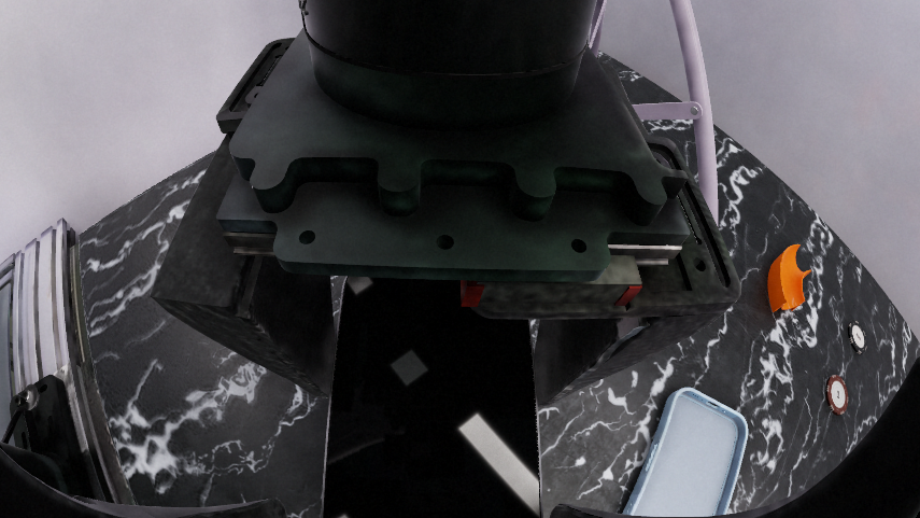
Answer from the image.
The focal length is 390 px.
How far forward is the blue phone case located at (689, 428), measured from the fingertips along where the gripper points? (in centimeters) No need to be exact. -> About 9 cm
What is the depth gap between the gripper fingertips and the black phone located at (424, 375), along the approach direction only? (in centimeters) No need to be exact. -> About 4 cm
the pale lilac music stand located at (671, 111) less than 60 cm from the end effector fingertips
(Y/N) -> Y
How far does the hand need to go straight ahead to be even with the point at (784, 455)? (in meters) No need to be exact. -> About 0.06 m
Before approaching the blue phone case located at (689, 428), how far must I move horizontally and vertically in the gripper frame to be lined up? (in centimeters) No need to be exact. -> 18 cm right, then 7 cm down
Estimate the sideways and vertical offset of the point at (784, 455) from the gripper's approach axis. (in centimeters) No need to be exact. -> 28 cm right, then 10 cm down
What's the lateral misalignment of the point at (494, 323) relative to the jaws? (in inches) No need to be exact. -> 1 in right
